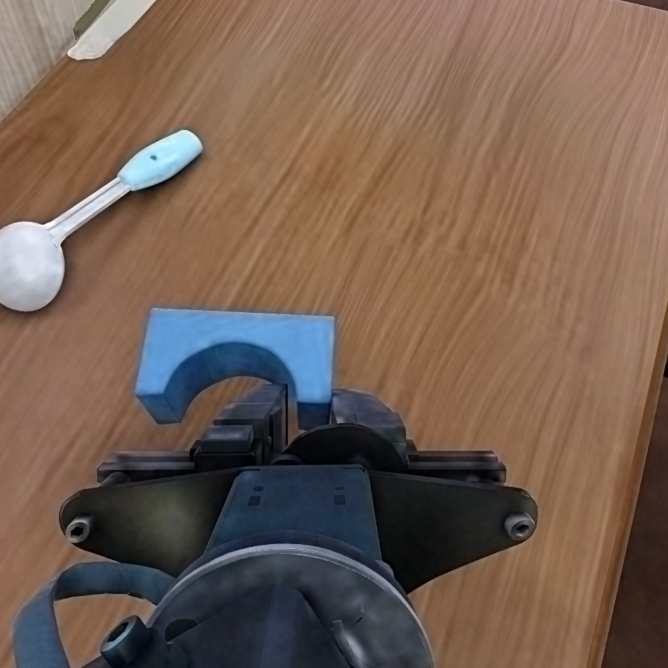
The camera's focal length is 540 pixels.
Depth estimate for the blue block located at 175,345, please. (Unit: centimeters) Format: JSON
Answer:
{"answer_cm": 17.4}
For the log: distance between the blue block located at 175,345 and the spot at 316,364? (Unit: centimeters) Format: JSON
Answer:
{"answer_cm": 4.6}
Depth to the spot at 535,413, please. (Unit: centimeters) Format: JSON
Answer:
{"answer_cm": 22.7}
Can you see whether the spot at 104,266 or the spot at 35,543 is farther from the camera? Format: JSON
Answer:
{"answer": "spot at 104,266"}
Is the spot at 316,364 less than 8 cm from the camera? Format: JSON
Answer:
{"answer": false}
